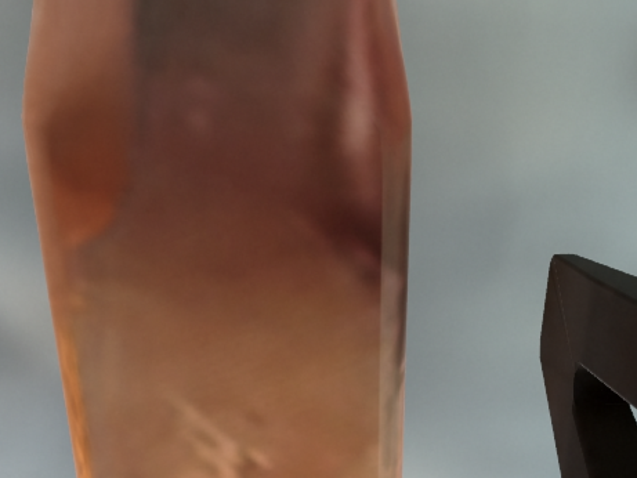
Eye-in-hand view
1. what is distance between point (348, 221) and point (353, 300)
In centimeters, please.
Straight line: 1 cm.
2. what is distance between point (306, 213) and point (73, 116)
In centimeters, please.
Straight line: 2 cm.
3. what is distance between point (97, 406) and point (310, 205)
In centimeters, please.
Straight line: 4 cm.
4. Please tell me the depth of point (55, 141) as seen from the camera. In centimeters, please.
Approximately 9 cm.
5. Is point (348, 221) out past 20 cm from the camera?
no
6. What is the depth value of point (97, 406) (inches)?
Roughly 4 in from the viewpoint.
